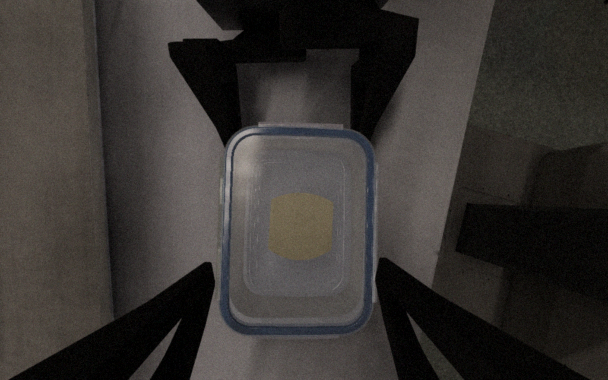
Which has the larger distance to the camera, the surface at (97,253) or the blue rimmed lid at (271,170)? Format: JSON
Answer:
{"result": "surface at (97,253)"}
Depth ordering question: the surface at (469,123) in front of the surface at (52,46) relative to the camera? Format: JSON
Answer:
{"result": false}
Judge whether the surface at (69,158) lies more than 30 centimetres away from the camera. Format: JSON
Answer:
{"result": false}
Is the surface at (82,190) or is the surface at (575,143) the farther one from the camera? Format: JSON
Answer:
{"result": "surface at (575,143)"}
Would you say the surface at (20,24) lies more than 7 centimetres from where the camera is? Format: JSON
Answer:
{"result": true}
How far does the surface at (97,253) sit from the blue rimmed lid at (271,170) in centimeters? Format: JSON
Answer:
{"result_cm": 14.0}
